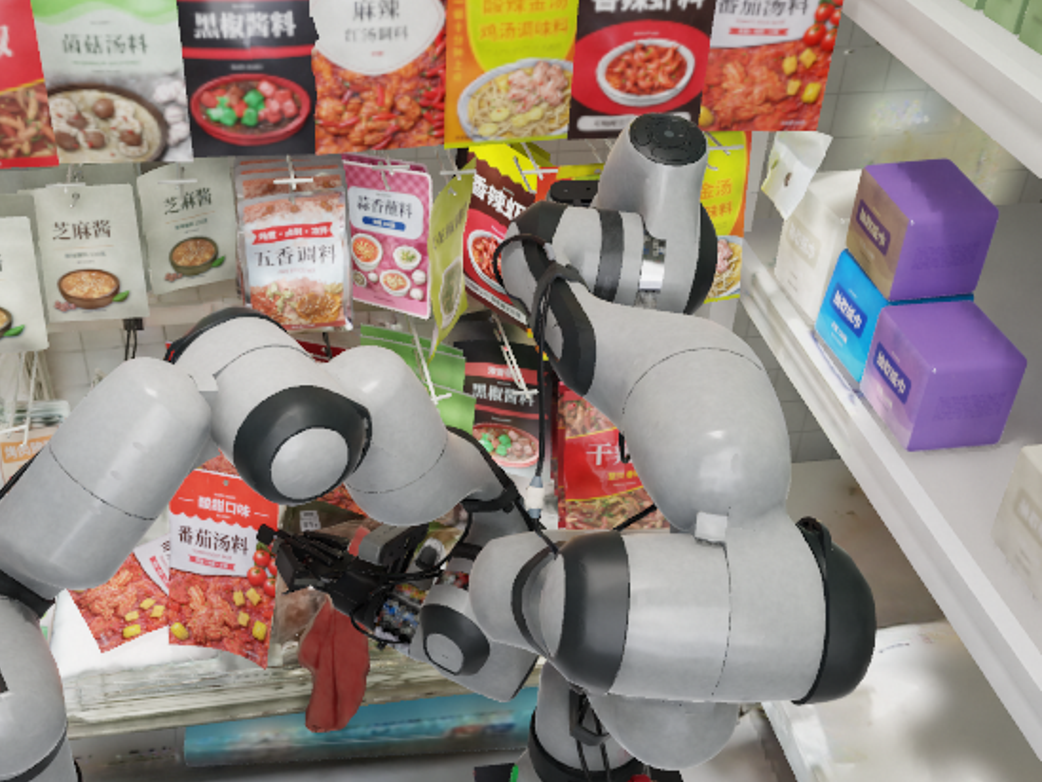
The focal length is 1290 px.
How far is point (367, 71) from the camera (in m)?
1.305
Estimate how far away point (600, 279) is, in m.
1.089
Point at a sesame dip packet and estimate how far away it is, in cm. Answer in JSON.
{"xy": [97, 257], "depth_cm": 148.0}
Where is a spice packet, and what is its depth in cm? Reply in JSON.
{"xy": [306, 249], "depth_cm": 145.9}
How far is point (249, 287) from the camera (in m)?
1.478
